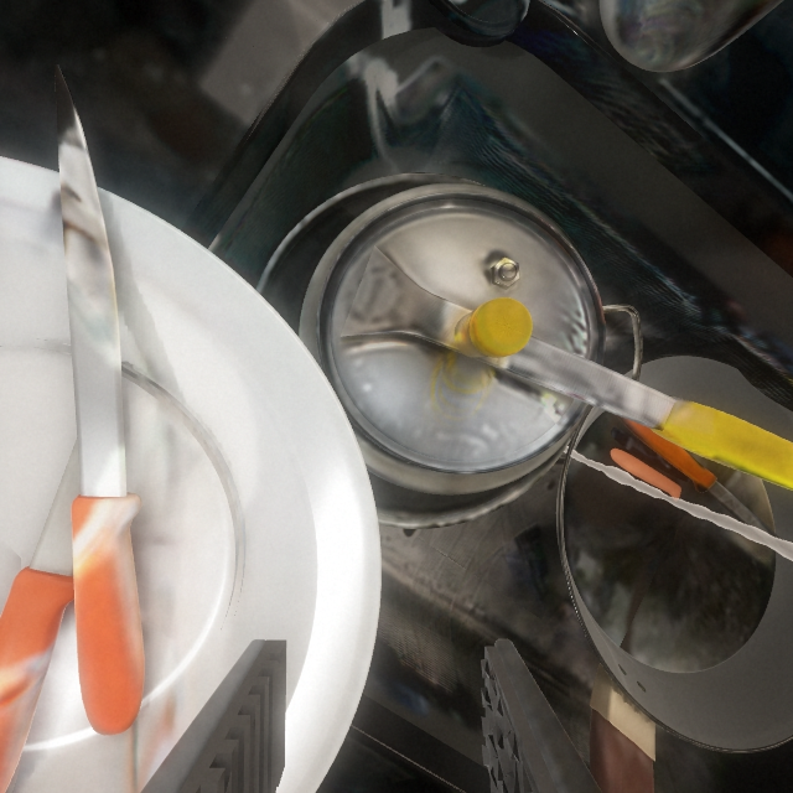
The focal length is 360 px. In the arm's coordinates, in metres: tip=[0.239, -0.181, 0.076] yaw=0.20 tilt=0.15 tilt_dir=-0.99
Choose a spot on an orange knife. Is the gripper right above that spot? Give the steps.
Orange knife: pixel (110, 582)
Going straight down, the gripper lands at: (379, 578)
Offset right in the picture ~ -0.083 m
Offset up in the picture ~ -0.001 m
Picture right, in the arm's axes = (cos(yaw), sin(yaw)) = (cos(0.20), sin(0.20)) = (0.980, 0.199)
Picture up, in the arm's axes = (-sin(yaw), cos(yaw)) = (-0.199, 0.980)
Move = offset right * picture right + offset up * picture up = -0.083 * (0.980, 0.199) + (-0.001) * (-0.199, 0.980) = (-0.081, -0.017) m
New position = tip + move = (0.239, -0.181) + (-0.081, -0.017) = (0.158, -0.198) m
Distance to move = sqrt((-0.081)**2 + (-0.017)**2) = 0.083 m
Lined up (within 0.02 m)? 0.083 >= 0.02, so no
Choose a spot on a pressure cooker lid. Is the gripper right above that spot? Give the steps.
Pressure cooker lid: pixel (454, 259)
Going straight down, the gripper lands at: (379, 578)
Offset right in the picture ~ 0.038 m
Offset up in the picture ~ 0.117 m
Picture right, in the arm's axes = (cos(yaw), sin(yaw)) = (cos(0.20), sin(0.20)) = (0.980, 0.199)
Picture up, in the arm's axes = (-sin(yaw), cos(yaw)) = (-0.199, 0.980)
Move = offset right * picture right + offset up * picture up = 0.038 * (0.980, 0.199) + 0.117 * (-0.199, 0.980) = (0.014, 0.122) m
New position = tip + move = (0.239, -0.181) + (0.014, 0.122) = (0.253, -0.059) m
Distance to move = sqrt(0.014**2 + 0.122**2) = 0.123 m
Lined up (within 0.02 m)? 0.123 >= 0.02, so no
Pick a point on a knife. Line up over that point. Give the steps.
Knife: pixel (635, 467)
Going straight down, the gripper lands at: (379, 578)
Offset right in the picture ~ 0.212 m
Offset up in the picture ~ -0.020 m, after correcting for the viewing angle (in raw pixels, the point is above the landing spot)
Picture right, in the arm's axes = (cos(yaw), sin(yaw)) = (cos(0.20), sin(0.20)) = (0.980, 0.199)
Picture up, in the arm's axes = (-sin(yaw), cos(yaw)) = (-0.199, 0.980)
Move = offset right * picture right + offset up * picture up = 0.212 * (0.980, 0.199) + (-0.020) * (-0.199, 0.980) = (0.212, 0.023) m
New position = tip + move = (0.239, -0.181) + (0.212, 0.023) = (0.451, -0.158) m
Distance to move = sqrt(0.212**2 + 0.023**2) = 0.213 m
Lined up before moving (within 0.02 m)? 0.213 >= 0.02, so no
